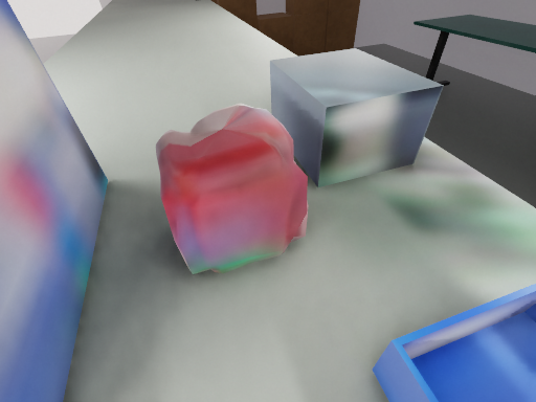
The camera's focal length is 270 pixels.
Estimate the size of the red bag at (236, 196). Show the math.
Physical size ≈ 10.5 cm
Edge pixels: (210, 113), (257, 261)
Size in pixels = √((257 - 210)² + (261 - 113)²) = 155 px
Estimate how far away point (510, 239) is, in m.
0.21
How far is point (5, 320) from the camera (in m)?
0.12
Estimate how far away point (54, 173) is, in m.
0.19
